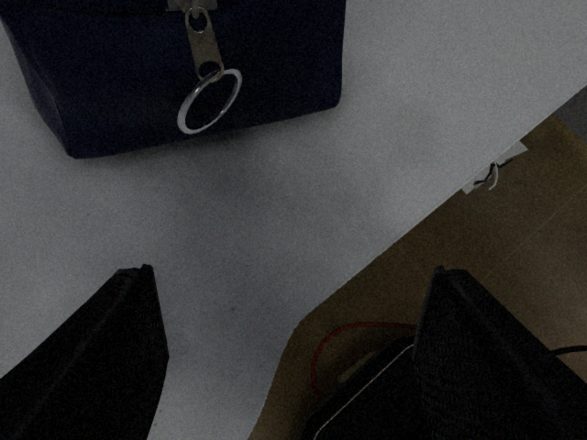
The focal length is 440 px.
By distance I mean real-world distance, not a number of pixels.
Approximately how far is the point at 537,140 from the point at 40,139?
1204 mm

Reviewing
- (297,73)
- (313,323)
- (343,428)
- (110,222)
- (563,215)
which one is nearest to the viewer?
(297,73)

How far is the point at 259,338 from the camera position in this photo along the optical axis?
7.56 inches

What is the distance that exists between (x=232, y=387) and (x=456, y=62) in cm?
20.7

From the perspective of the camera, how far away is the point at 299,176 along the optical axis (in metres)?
0.22

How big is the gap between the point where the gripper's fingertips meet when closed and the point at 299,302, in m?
0.12

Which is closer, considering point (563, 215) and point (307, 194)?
point (307, 194)

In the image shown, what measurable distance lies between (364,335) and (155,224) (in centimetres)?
81.5

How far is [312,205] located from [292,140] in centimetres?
3.6

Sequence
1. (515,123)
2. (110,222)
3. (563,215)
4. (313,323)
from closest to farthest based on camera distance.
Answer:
(110,222) < (515,123) < (313,323) < (563,215)

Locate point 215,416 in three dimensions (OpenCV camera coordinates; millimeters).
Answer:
(-32, 81, 181)

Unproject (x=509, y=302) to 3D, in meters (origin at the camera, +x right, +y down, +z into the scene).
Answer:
(0.492, 0.187, 0.997)

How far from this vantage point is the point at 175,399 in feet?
0.60

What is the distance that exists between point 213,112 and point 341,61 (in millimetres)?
61

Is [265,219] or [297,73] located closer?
[297,73]

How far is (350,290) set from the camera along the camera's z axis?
3.201 ft

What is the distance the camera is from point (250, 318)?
0.19 metres

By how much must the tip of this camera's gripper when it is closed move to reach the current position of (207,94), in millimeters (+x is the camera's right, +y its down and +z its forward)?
(-31, -62, 79)

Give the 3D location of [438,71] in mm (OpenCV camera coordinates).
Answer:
(81, -83, 243)

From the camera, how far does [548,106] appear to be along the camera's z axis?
0.24m

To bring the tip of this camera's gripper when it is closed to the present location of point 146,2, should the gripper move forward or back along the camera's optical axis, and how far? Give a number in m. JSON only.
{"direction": "forward", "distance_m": 0.042}

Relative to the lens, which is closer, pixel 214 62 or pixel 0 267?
pixel 214 62

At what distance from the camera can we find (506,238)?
1044 mm

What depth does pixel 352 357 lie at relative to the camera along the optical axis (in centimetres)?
93.2

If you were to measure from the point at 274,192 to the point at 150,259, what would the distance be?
2.57 inches

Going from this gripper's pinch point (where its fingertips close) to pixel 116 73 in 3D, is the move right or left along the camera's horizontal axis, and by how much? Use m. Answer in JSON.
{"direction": "left", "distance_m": 0.056}

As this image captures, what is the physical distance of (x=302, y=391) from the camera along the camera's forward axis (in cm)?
90.3
